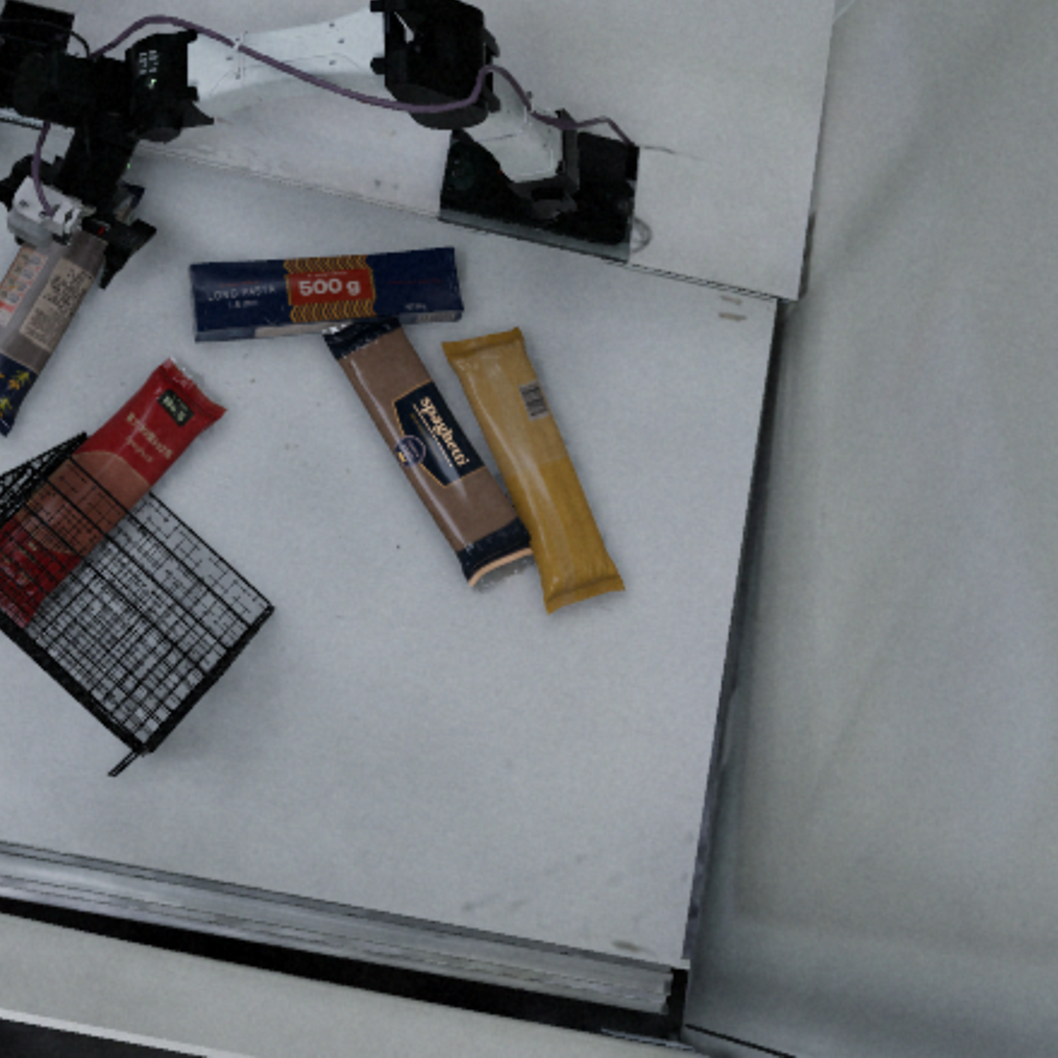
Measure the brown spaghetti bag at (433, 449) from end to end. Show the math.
Physical size ≈ 29.7 cm
Endpoints: (357, 322), (509, 574)
Apparent size = √((509 − 357)² + (574 − 322)²) = 294 px
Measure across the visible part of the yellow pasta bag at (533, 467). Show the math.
Physical size ≈ 28.7 cm
Endpoints: (482, 336), (585, 598)
Apparent size = √((585 − 482)² + (598 − 336)²) = 282 px
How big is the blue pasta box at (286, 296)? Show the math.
Physical size ≈ 27.5 cm
Endpoints: (190, 303), (458, 285)
Apparent size = √((458 − 190)² + (303 − 285)²) = 269 px
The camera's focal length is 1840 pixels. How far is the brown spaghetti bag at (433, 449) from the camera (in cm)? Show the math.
Depth = focal length × physical size ÷ apparent size = 1840 × 29.7 ÷ 294 = 185.9 cm
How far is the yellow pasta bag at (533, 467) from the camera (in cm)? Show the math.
Depth = focal length × physical size ÷ apparent size = 1840 × 28.7 ÷ 282 = 187.3 cm
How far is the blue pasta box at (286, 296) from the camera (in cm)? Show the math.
Depth = focal length × physical size ÷ apparent size = 1840 × 27.5 ÷ 269 = 188.1 cm
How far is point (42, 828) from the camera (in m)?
1.749
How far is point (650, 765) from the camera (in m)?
1.849
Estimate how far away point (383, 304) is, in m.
1.853
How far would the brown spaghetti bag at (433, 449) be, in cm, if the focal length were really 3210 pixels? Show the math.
Depth = focal length × physical size ÷ apparent size = 3210 × 29.7 ÷ 294 = 324.3 cm
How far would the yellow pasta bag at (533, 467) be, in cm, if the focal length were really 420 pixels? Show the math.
Depth = focal length × physical size ÷ apparent size = 420 × 28.7 ÷ 282 = 42.7 cm
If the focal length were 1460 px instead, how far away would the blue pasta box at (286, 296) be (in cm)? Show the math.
Depth = focal length × physical size ÷ apparent size = 1460 × 27.5 ÷ 269 = 149.3 cm
